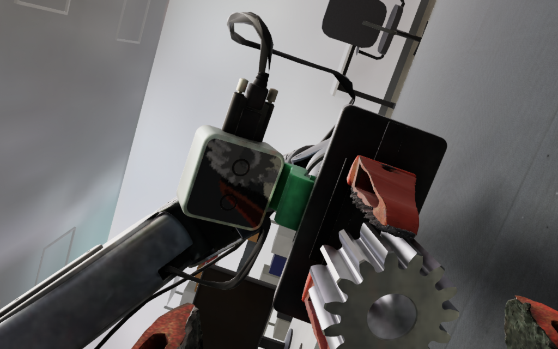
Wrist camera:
Input: How much approach distance remains between the fingertips and the planetary gear at (383, 276)? Give it in mm. Digits only.
Output: 37
Input: Does pointing the jaws straight at the spot at (356, 109) require an upward or a downward shift in the gripper camera image?
Output: up
Input: Is the spot at (426, 218) less than 300 mm away from the gripper tips or not?
Output: No.
